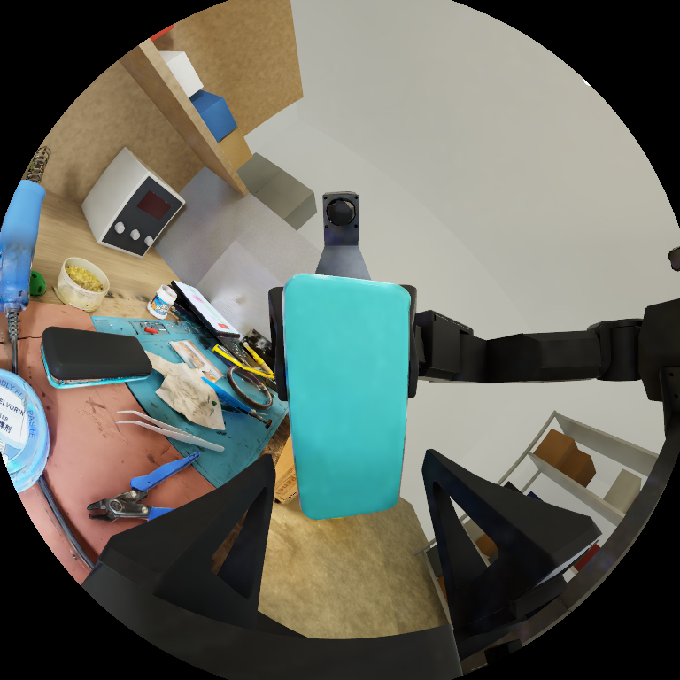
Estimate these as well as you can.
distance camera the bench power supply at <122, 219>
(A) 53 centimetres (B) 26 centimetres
(B) 26 centimetres
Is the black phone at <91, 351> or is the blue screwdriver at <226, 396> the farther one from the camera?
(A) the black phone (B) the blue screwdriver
(B) the blue screwdriver
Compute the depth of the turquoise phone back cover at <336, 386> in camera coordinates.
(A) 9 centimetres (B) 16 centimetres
(A) 9 centimetres
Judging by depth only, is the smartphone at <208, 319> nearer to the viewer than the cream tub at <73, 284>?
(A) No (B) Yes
(A) No
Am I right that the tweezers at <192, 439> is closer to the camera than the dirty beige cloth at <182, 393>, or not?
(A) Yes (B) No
(A) Yes
